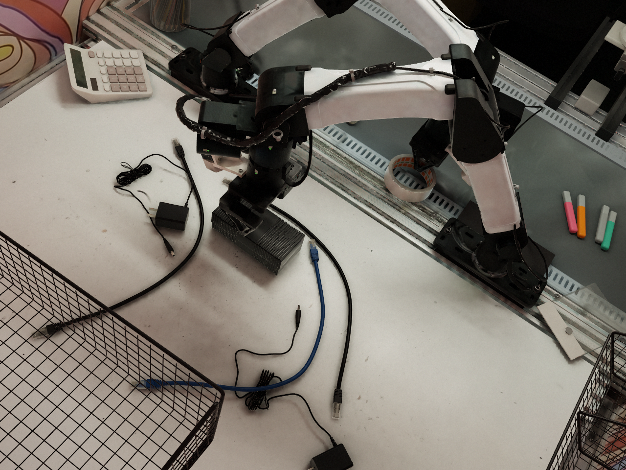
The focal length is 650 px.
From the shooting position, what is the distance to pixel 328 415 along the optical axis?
3.132 feet

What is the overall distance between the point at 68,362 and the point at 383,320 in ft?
1.582

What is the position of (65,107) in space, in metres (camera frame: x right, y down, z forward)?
(-0.446, -0.230, 1.175)

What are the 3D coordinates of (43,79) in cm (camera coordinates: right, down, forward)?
(-50.8, -29.3, 122.6)

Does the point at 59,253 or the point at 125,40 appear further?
the point at 125,40

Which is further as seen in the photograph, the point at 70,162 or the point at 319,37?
the point at 319,37

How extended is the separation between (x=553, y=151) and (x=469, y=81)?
66.5 centimetres

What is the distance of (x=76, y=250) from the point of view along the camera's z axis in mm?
1026

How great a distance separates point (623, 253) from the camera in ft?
4.026

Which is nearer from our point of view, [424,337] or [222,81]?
[424,337]

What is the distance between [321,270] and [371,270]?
0.283ft

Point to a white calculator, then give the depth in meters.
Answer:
(112, 78), 1.201 meters

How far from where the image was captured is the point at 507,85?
1.418 metres

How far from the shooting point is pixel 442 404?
3.266ft

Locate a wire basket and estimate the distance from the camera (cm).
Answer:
[209, 438], 53.0 cm

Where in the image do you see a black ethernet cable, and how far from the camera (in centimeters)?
[350, 314], 103.8 centimeters

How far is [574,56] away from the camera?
2756mm

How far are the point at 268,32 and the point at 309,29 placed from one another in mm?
358

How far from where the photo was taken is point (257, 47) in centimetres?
110.8

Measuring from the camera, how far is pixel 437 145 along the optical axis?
112.6 centimetres
